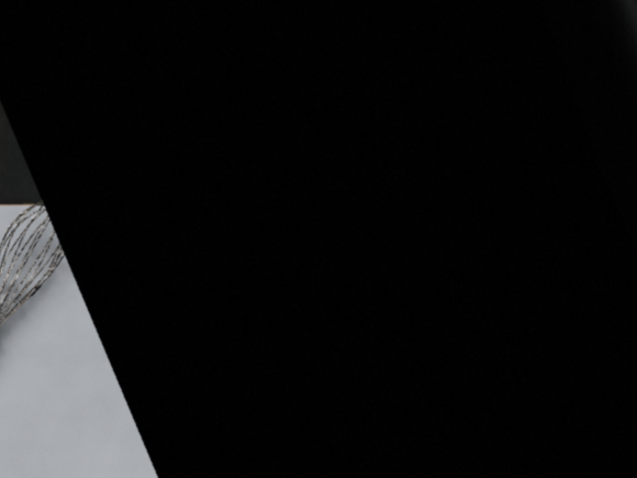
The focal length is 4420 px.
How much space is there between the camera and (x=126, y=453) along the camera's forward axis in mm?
3824

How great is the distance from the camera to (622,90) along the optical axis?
200.7 centimetres

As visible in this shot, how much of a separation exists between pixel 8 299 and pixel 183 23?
2166mm

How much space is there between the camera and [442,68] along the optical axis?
1932 millimetres

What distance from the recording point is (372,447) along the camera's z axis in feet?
6.703

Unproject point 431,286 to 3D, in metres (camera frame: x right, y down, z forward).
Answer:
(0.051, 0.021, 1.992)

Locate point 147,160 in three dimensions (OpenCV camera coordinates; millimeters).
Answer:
(-74, -34, 1915)

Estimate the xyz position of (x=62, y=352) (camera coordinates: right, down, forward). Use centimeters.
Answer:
(-22.9, 10.1, 395.0)

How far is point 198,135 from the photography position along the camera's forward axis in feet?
6.279

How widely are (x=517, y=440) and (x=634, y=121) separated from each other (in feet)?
0.524

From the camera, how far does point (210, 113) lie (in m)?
1.909

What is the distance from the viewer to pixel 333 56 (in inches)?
75.04

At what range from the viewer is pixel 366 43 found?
1906 mm

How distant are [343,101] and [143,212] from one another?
0.100 metres

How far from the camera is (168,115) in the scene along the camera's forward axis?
6.244 feet

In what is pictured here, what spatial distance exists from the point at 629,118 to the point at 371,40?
0.542 feet

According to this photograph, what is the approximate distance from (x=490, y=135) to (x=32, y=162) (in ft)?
0.680
